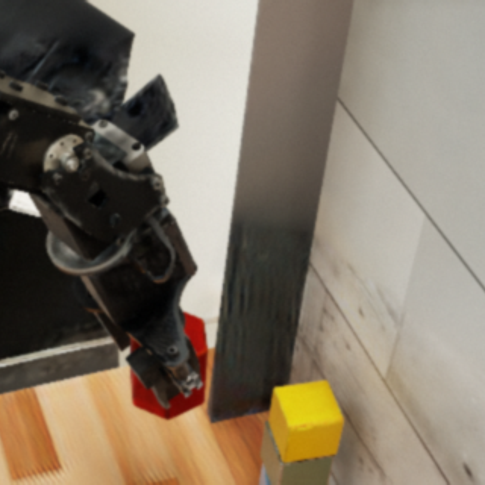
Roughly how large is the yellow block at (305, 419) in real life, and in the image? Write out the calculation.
Actual span ≈ 3.8 cm
Edge pixels: (300, 383), (312, 457)
Apparent span = sqrt((312 - 300)^2 + (457 - 383)^2) = 75 px
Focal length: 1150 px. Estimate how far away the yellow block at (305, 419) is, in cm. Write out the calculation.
Distance = focal length * actual span / apparent span = 1150 * 3.8 / 75 = 58.3 cm
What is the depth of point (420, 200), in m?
0.486
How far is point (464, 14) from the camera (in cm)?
42.7
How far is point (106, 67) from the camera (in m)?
0.972
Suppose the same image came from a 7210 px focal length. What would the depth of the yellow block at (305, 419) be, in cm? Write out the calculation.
Distance = focal length * actual span / apparent span = 7210 * 3.8 / 75 = 365.3 cm
